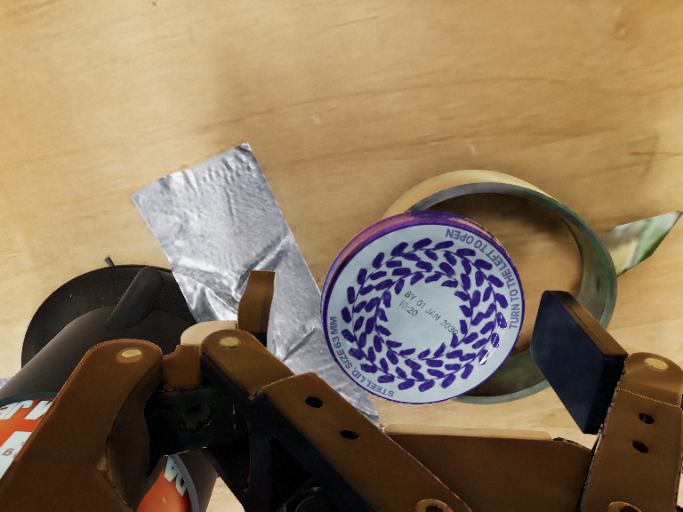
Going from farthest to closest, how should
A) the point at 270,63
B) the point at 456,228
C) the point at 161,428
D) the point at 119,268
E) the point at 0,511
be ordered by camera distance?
the point at 119,268, the point at 270,63, the point at 456,228, the point at 161,428, the point at 0,511

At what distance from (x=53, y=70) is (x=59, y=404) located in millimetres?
146

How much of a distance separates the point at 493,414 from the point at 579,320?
10.1cm

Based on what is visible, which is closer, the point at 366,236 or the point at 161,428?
the point at 161,428

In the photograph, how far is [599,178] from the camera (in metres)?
0.198

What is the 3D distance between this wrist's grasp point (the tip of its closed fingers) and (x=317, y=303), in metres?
0.053

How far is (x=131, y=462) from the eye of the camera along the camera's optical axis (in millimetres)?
94

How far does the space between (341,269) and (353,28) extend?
0.264ft

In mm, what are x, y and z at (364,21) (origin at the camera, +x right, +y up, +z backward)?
(7, 77, -185)

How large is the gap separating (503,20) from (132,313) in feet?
0.525

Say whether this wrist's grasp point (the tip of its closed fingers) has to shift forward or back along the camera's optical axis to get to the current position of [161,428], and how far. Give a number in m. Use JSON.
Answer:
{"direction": "back", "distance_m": 0.063}

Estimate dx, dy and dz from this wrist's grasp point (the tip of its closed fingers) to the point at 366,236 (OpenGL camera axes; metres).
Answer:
(-0.010, 0.019, -0.001)

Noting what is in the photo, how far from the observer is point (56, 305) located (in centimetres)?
22.0

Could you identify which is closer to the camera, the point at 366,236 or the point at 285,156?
the point at 366,236

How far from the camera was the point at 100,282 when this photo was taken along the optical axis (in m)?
0.216

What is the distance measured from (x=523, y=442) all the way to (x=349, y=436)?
0.104 ft

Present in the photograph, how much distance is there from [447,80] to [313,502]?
0.149 m

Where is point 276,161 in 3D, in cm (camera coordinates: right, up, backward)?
(-2.3, 3.4, -20.1)

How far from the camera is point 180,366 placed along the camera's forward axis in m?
0.114

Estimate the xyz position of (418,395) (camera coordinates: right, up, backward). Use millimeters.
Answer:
(26, -47, -189)

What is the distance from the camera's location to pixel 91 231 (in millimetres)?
213

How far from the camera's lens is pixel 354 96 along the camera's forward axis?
0.633 feet

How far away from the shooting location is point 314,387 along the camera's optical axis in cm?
9.5

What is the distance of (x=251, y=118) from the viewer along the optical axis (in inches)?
7.75

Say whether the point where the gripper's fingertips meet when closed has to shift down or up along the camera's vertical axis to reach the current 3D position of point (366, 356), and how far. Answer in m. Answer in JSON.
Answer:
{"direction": "down", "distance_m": 0.020}

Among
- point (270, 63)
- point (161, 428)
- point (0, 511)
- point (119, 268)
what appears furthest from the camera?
point (119, 268)

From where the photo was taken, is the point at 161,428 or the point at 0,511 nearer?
the point at 0,511
